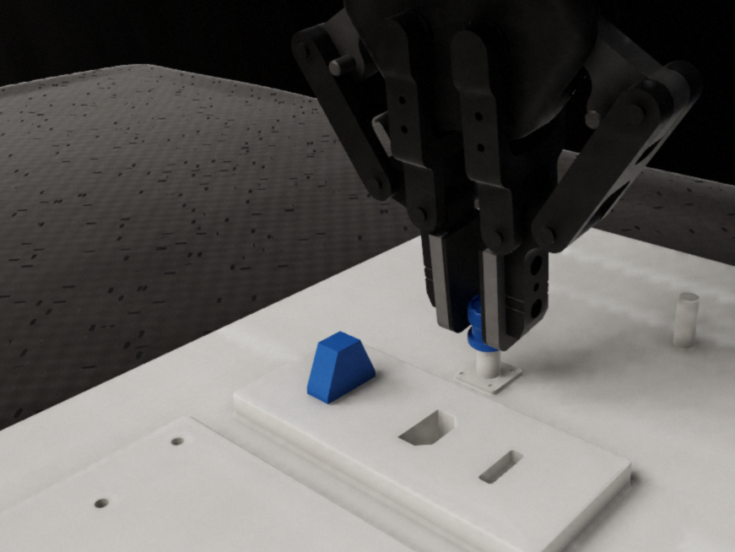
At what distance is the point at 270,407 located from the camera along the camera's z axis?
0.28 metres

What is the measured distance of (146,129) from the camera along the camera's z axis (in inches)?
24.88

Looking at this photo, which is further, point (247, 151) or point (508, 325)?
point (247, 151)

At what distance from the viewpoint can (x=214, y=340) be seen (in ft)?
1.11

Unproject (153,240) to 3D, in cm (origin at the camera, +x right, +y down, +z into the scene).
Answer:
(-10.5, -1.7, 44.6)

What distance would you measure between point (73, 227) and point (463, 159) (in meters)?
0.26

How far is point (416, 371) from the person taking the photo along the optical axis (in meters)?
0.30

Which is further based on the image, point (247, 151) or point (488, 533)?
point (247, 151)

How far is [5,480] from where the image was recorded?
0.27m

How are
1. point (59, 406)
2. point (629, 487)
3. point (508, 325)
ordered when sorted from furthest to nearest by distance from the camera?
1. point (59, 406)
2. point (508, 325)
3. point (629, 487)

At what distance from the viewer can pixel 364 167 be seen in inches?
11.21

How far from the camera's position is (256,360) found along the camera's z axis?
1.062 feet

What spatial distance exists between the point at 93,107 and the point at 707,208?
1.527 feet

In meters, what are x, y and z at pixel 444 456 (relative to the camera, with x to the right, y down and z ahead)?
(0.022, 0.051, 0.254)

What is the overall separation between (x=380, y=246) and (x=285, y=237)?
0.05 m

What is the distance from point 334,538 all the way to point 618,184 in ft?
0.38

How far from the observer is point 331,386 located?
279 millimetres
